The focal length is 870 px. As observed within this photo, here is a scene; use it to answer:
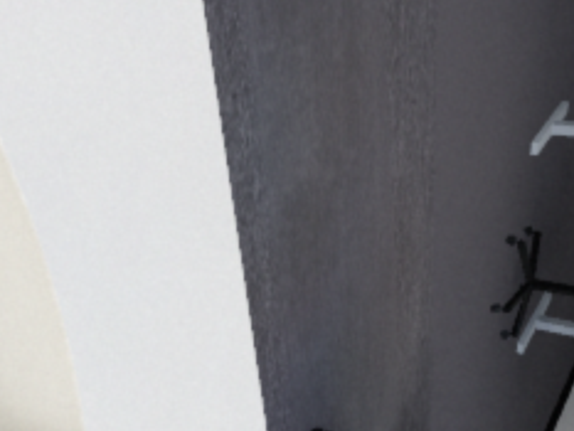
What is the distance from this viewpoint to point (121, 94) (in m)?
0.521

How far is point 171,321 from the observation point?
0.606m

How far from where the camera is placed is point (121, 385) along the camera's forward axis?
56.3 centimetres

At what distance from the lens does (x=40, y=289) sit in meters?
0.072

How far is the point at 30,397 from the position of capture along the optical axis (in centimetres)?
6.8
